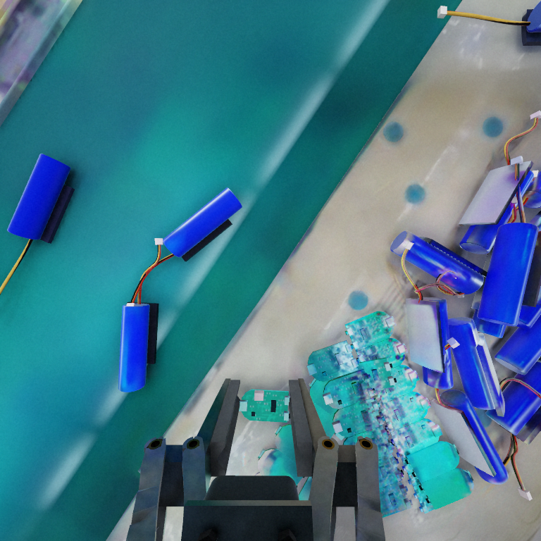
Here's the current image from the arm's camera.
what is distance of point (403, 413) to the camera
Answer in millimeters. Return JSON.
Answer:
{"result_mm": 191}
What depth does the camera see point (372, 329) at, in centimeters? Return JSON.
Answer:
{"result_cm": 19.2}
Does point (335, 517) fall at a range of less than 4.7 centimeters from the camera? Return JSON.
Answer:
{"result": false}
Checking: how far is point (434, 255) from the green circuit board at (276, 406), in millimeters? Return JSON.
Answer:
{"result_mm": 169}
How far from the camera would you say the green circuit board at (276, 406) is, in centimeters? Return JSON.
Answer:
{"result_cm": 18.2}
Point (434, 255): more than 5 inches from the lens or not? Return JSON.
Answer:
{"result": true}
